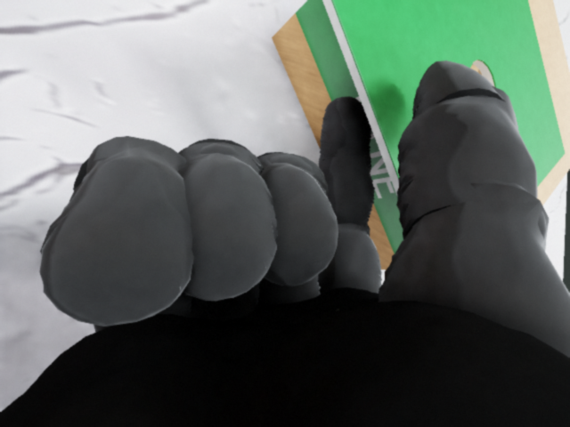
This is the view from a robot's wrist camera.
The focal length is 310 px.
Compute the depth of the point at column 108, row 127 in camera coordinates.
roughly 12.9cm
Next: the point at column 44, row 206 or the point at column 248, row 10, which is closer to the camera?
the point at column 44, row 206
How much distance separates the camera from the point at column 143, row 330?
roughly 5.5cm
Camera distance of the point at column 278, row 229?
roughly 5.4cm
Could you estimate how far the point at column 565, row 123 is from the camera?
roughly 20.7cm
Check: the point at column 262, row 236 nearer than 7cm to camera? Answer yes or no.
yes
